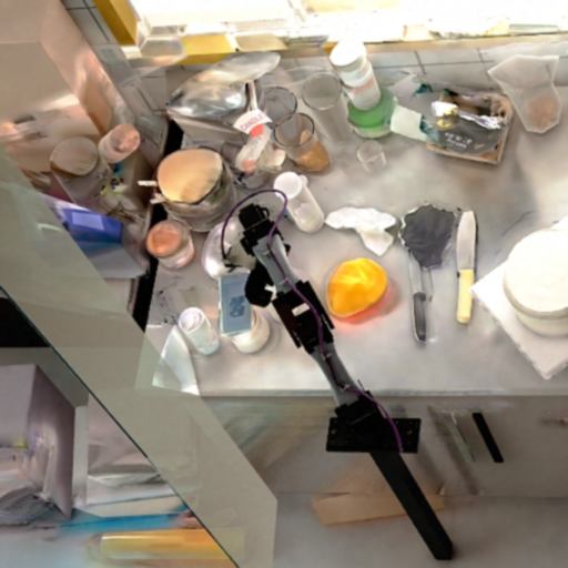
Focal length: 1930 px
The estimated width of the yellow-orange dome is 0.5 feet.
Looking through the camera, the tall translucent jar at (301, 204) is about 14.9 feet away.
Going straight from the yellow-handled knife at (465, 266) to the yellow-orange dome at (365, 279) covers 0.8 feet.
